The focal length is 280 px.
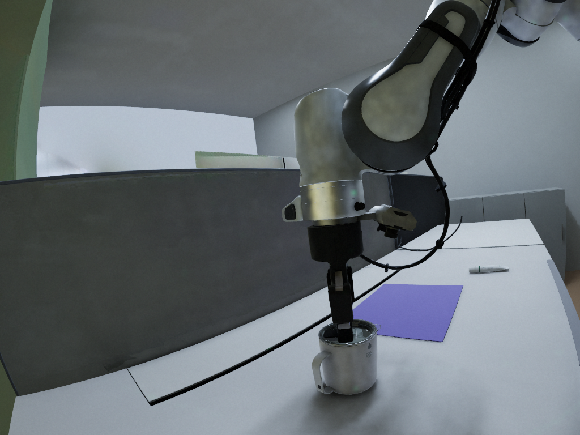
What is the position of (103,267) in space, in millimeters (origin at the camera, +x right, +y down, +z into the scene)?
(-370, 100, 458)

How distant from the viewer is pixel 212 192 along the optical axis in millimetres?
651

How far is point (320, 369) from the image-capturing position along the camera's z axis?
437mm

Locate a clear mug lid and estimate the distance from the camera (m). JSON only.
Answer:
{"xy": [362, 329], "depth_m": 0.398}

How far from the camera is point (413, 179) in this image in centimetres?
161.5

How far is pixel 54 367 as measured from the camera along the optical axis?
1.137 feet

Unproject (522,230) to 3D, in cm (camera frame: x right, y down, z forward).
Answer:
(130.3, 7.1, 116.5)

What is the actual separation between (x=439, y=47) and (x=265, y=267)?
65.6cm

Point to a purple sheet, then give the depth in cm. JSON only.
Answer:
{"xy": [409, 303], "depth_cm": 64.8}

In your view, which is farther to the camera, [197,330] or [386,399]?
[197,330]

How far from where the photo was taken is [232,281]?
673mm

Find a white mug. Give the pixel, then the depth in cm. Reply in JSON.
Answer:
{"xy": [357, 365], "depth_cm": 34.1}

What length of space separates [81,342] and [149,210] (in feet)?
1.044

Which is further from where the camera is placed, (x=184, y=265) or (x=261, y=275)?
(x=261, y=275)

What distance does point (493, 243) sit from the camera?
1047mm

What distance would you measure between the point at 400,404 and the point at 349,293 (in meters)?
0.189

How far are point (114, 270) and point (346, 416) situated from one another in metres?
0.491

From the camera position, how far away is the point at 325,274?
36.63 inches

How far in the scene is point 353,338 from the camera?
0.364 metres

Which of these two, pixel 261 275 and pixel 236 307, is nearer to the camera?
pixel 236 307
